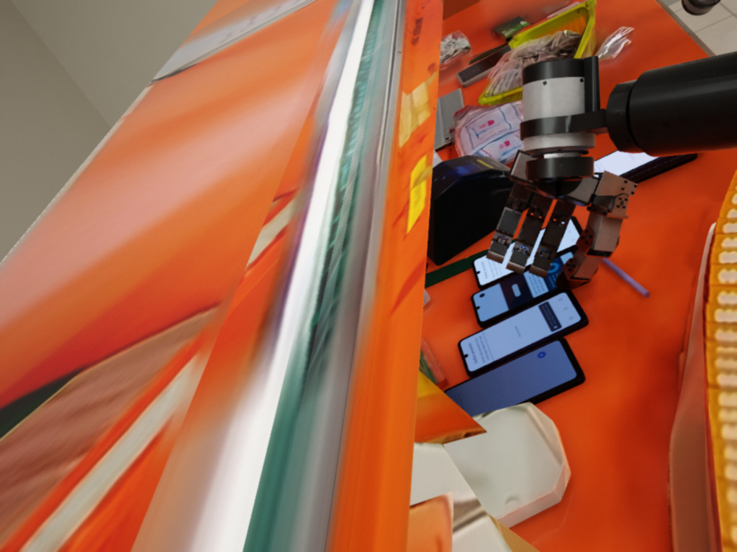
Straight-line distance, the clear plastic bag at x=619, y=41 to the spot at x=522, y=455: 101 cm.
Between the spot at x=535, y=326 and the spot at x=516, y=470, the distance is 23 cm.
Measured from the camera, the farther of the spot at x=516, y=470 and the spot at x=704, y=355 is the spot at x=516, y=470.
From where the picture was taken, the clear plastic bag at x=619, y=41 is about 144 cm away.
